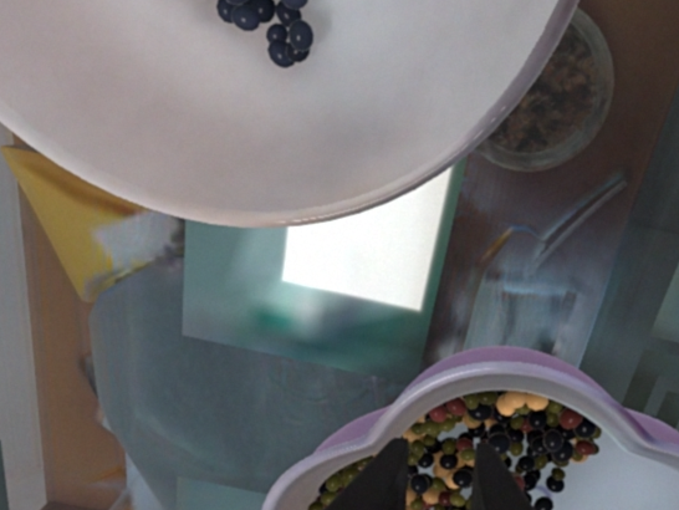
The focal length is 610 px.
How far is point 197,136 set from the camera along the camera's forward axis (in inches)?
5.60

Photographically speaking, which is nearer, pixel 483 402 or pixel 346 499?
pixel 346 499

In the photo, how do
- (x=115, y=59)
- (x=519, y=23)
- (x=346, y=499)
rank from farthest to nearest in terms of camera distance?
(x=115, y=59)
(x=519, y=23)
(x=346, y=499)

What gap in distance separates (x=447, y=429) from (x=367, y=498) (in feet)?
0.304

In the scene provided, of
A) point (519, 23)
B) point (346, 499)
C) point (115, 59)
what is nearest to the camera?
point (346, 499)

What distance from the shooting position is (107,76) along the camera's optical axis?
0.143 metres

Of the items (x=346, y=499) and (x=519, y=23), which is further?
(x=519, y=23)

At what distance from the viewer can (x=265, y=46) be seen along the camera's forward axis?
0.504ft

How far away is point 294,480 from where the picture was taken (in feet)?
0.585

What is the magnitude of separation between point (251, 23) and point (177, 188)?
47 mm

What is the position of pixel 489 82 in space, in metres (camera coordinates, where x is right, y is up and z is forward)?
(0.028, 0.032, 0.113)

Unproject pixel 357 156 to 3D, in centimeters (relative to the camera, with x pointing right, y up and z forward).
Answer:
(0.5, 2.0, 13.1)

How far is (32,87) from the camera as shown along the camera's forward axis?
0.131 metres

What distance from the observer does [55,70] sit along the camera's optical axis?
0.136 meters

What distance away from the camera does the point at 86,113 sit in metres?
0.135

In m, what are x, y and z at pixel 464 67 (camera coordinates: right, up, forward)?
(0.026, 0.038, 0.125)

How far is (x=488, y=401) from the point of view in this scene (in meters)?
0.159

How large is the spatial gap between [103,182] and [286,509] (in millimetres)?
112

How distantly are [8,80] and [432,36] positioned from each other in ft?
0.270

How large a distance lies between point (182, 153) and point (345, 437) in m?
0.097

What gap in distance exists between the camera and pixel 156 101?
145mm

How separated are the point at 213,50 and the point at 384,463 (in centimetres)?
10.5
